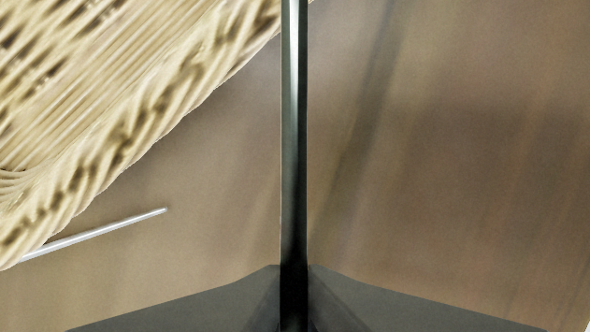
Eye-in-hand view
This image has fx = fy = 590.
distance camera to the surface at (369, 93): 229 millimeters
measured depth of the surface at (550, 83): 237 millimeters
d(the surface at (414, 60), the surface at (369, 93)): 21 millimeters
